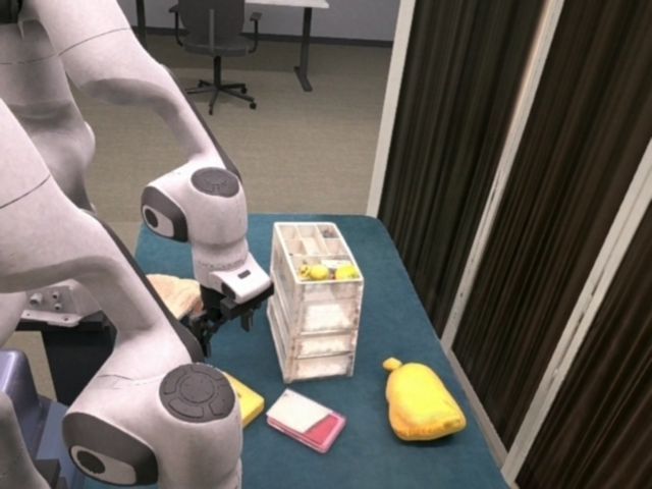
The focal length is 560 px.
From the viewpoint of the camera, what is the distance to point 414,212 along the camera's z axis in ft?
7.036

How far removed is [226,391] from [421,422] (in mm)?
546

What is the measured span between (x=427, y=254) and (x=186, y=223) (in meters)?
1.454

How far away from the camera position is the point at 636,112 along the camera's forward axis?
1.245 m

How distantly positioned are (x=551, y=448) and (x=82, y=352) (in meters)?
1.289

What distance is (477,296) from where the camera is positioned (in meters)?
1.986

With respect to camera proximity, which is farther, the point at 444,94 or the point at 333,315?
the point at 444,94

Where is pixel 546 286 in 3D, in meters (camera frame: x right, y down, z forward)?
(0.627, 0.120, 1.583)

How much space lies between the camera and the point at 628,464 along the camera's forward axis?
52.36 inches

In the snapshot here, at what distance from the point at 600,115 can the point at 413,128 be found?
76.3 centimetres

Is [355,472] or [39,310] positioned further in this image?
[39,310]

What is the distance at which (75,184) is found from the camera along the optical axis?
38.97 inches

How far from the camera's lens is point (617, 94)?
1.299m

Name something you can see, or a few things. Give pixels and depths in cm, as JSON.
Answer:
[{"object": "yellow plush toy", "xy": [438, 414], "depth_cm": 98.2}, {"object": "white drawer organizer", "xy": [308, 347], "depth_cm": 106.5}, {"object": "flat case", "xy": [310, 429], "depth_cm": 98.9}]

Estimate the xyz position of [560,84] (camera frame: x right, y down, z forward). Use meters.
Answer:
(0.636, -0.435, 1.509)

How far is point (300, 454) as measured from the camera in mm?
970

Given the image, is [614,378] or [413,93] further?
[413,93]

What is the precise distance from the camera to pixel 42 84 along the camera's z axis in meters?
0.923
